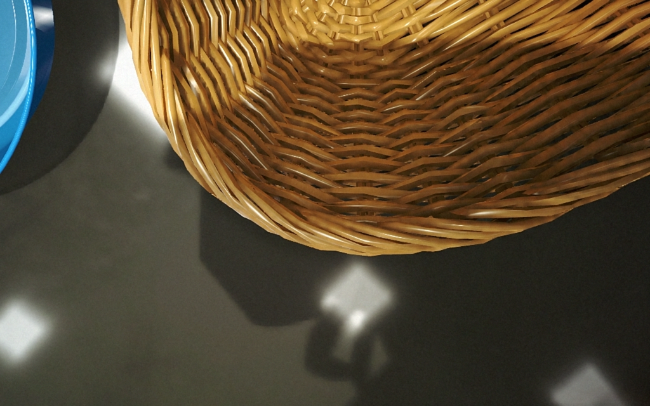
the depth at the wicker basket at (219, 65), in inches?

around 7.4 inches

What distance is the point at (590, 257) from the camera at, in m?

around 0.240 meters

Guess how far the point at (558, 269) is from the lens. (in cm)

around 24.1 centimeters

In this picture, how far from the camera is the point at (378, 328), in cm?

around 24.8 centimeters

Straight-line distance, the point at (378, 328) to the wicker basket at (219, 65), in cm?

around 11.1 centimeters

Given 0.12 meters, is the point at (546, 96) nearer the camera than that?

no

